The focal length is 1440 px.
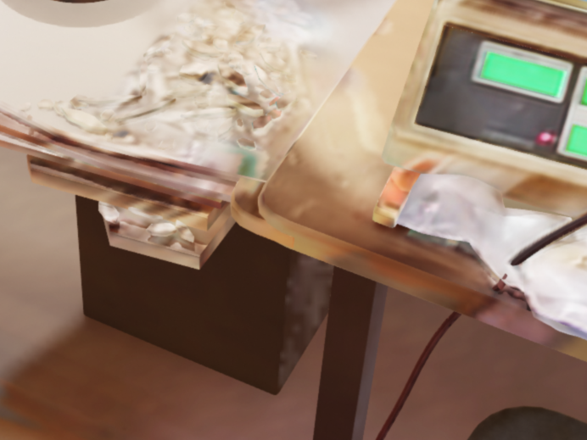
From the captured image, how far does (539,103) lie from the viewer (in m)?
1.002

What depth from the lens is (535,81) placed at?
3.291 ft

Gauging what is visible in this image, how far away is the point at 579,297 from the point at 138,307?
0.624 metres

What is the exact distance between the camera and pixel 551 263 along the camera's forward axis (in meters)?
0.981

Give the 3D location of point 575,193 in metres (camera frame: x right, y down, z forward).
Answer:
(0.197, -0.018, 1.001)

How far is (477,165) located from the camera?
101.0 centimetres

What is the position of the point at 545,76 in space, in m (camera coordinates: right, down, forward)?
(0.175, -0.100, 1.003)

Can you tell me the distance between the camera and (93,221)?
1.408m

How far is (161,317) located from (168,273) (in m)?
0.072

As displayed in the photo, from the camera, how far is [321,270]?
1.446 m

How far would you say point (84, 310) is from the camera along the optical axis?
4.980 ft

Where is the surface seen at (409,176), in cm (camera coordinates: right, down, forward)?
(8.3, -3.1, 103.4)

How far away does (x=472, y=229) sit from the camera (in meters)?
1.005

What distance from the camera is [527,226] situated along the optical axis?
1.003 m
